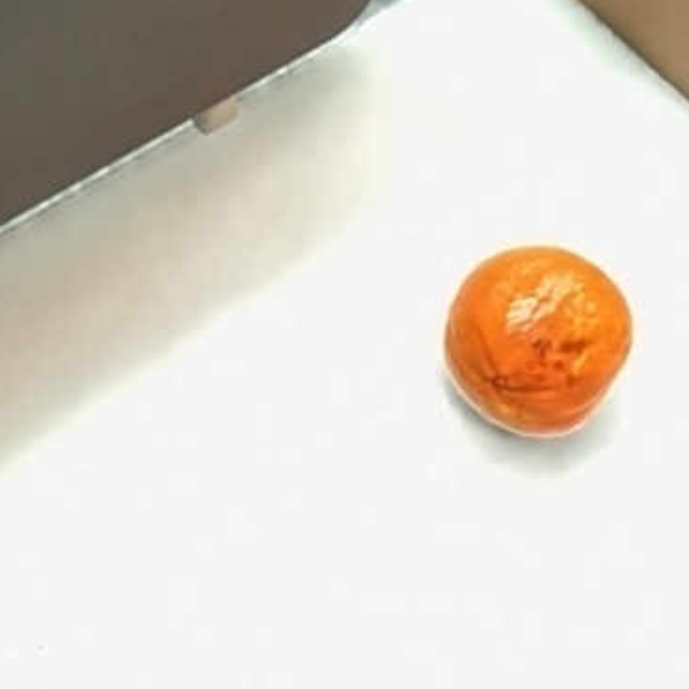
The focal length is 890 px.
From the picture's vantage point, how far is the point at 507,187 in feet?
1.460

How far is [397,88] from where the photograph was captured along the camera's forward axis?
18.46 inches

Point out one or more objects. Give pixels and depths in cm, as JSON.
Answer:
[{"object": "orange fruit", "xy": [527, 339], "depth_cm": 33.6}]

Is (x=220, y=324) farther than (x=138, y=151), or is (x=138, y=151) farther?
(x=138, y=151)

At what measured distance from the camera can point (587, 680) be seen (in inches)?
14.15

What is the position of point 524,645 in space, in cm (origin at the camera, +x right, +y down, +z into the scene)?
(7.0, 11.6, 36.4)

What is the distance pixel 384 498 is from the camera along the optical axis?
1.264ft

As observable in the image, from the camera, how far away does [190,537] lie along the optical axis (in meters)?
0.378

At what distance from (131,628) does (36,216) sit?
204 mm

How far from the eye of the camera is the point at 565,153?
0.453 meters

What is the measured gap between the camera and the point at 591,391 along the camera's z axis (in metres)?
0.347

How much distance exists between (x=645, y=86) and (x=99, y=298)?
304 mm

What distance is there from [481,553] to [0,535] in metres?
0.201

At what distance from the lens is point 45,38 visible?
33.5 centimetres

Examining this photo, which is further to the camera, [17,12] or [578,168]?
[578,168]

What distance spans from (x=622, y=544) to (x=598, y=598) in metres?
0.024

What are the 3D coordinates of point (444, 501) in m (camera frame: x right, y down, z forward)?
(0.041, 0.065, 0.385)

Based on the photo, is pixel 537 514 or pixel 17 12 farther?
pixel 537 514
